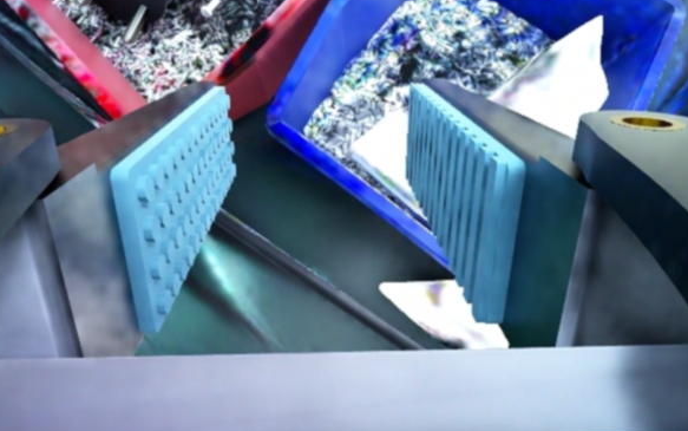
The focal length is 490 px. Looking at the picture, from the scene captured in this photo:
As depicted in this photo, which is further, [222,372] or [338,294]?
[338,294]

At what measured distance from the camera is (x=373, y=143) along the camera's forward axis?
18.0 centimetres

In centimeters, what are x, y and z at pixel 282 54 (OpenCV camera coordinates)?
(-2.3, -6.0, 18.1)

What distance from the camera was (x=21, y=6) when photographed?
0.538ft

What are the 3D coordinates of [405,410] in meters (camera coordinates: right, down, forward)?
(0.003, 0.008, 0.021)

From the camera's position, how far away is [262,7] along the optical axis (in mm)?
203

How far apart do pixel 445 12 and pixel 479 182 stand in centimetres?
16.8

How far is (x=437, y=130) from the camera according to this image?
8.4cm

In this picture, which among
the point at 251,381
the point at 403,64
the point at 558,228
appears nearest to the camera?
the point at 251,381

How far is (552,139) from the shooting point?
0.060 meters

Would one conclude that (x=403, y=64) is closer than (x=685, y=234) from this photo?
No

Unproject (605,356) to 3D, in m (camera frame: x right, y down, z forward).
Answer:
(0.012, 0.006, 0.023)

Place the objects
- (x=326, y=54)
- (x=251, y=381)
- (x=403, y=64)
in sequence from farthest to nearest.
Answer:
1. (x=403, y=64)
2. (x=326, y=54)
3. (x=251, y=381)

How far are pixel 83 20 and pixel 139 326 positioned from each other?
18.1 centimetres

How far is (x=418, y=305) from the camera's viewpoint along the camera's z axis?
7.35 inches

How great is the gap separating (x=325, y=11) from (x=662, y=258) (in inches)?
5.88

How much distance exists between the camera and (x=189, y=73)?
0.634ft

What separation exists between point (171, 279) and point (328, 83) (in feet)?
0.455

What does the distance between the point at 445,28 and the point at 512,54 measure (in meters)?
0.030

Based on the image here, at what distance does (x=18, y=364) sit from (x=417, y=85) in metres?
0.096

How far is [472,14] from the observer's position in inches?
8.17

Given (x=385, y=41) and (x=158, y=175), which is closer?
(x=158, y=175)

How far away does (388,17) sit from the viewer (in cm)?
20.2
